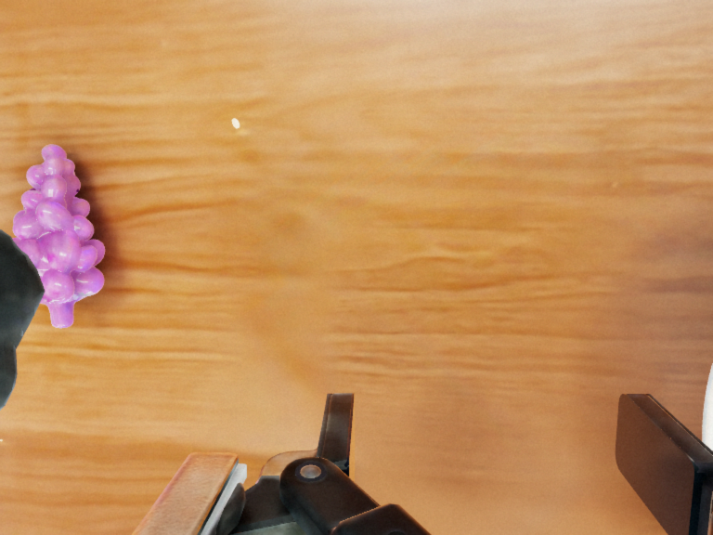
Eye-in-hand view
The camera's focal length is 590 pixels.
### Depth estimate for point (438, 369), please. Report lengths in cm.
about 27.7 cm

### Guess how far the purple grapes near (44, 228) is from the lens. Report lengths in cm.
about 26.4 cm

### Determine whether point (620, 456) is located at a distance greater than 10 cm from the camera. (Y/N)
Y

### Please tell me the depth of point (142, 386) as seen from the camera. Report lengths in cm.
about 30.9 cm

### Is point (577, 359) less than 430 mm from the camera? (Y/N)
Y

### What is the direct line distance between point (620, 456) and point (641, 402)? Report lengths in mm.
about 18 mm

